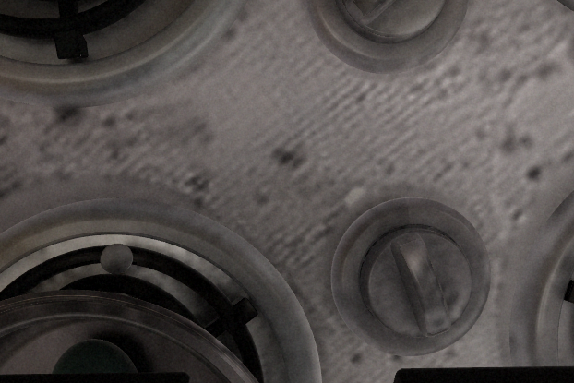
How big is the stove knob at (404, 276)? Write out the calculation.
Actual size: about 3.6 cm
Edge pixels: (366, 257), (466, 307)
Apparent size = sqrt((466 - 366)^2 + (307 - 257)^2) = 112 px
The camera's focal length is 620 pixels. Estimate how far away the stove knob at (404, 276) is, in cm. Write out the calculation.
Distance = focal length * actual size / apparent size = 620 * 3.6 / 112 = 19.9 cm
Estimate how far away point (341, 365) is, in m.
0.213
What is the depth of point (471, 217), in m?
0.210
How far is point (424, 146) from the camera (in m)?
0.208
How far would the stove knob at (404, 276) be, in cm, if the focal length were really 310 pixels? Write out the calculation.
Distance = focal length * actual size / apparent size = 310 * 3.6 / 112 = 10.0 cm
